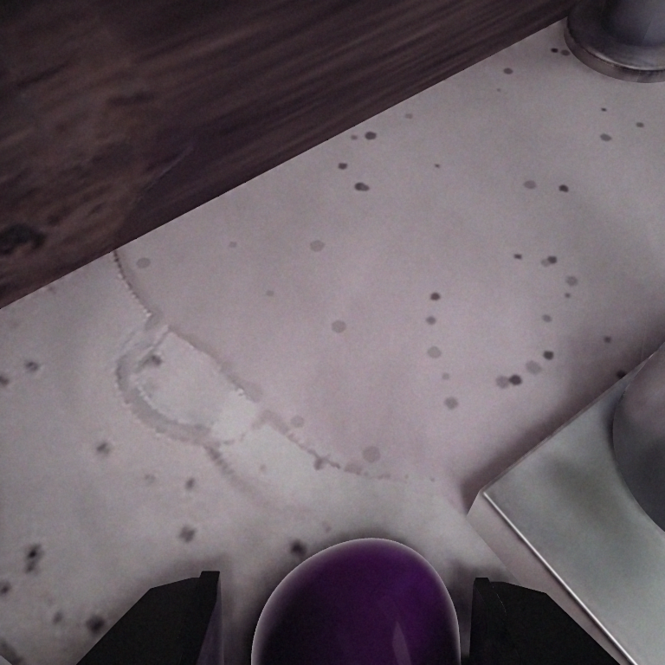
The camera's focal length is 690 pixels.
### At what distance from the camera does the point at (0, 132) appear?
approx. 14.1 centimetres

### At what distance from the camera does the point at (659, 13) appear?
approx. 21.2 centimetres

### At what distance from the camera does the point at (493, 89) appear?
approx. 22.0 centimetres

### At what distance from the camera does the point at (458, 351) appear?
approx. 16.8 centimetres

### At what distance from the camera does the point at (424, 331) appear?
approx. 17.1 centimetres

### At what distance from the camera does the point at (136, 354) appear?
approx. 16.8 centimetres

